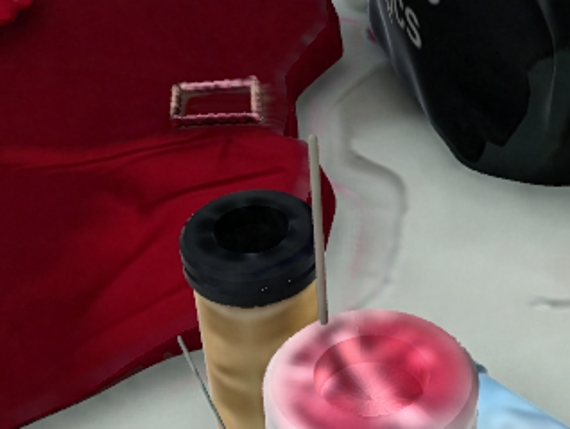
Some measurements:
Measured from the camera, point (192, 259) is 0.124 metres away.
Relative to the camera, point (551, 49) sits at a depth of 0.192 metres.
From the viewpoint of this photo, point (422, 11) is 0.230 metres away.
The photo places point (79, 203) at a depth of 0.215 metres.
